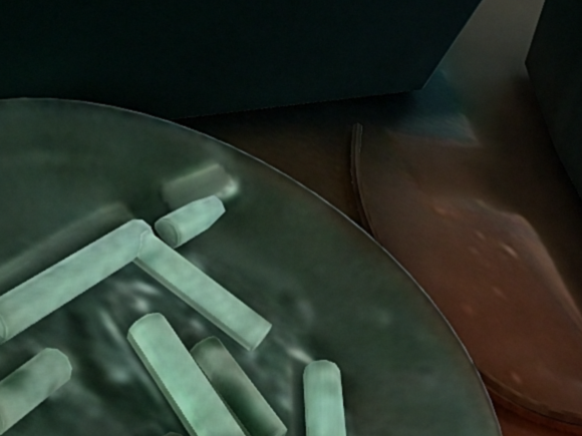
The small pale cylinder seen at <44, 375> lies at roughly 164 mm from the camera.
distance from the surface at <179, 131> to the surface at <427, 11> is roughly 110 mm
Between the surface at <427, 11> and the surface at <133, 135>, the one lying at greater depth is the surface at <427, 11>.
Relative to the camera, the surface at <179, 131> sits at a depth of 226 mm.
